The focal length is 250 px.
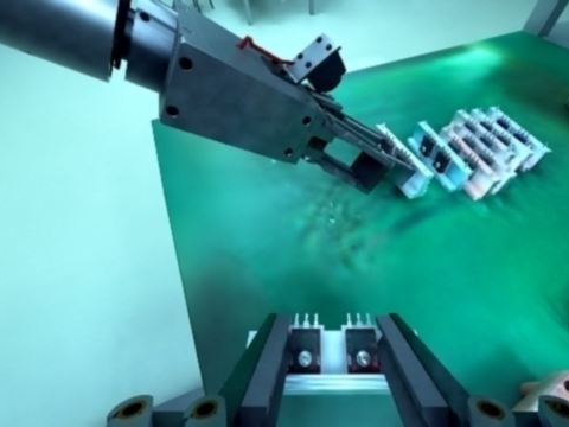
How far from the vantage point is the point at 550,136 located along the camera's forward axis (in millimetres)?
288

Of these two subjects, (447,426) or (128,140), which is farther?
(128,140)

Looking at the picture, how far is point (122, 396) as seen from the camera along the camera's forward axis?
855 millimetres

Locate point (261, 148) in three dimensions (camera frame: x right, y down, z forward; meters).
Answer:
(-0.012, -0.039, 0.156)

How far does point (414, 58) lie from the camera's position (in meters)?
0.446

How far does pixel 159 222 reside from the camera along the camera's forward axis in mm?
1249

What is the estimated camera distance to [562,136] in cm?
28.6

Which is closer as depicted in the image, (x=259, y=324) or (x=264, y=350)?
(x=264, y=350)

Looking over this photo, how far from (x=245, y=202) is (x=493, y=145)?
0.289 m

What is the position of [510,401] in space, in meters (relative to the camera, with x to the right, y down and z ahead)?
(0.155, 0.129, 0.150)

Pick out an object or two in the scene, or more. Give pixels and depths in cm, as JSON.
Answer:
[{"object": "electronic component", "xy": [424, 148], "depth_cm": 27.9}, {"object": "heat sink bar", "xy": [483, 187], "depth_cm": 23.9}]

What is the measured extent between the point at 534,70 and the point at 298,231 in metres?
0.529

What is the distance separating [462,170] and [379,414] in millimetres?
231

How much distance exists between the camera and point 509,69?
39.6 cm

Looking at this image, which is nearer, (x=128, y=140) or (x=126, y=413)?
(x=126, y=413)

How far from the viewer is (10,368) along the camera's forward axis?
960 millimetres

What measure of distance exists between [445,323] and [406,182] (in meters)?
0.130

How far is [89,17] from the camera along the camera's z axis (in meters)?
0.112
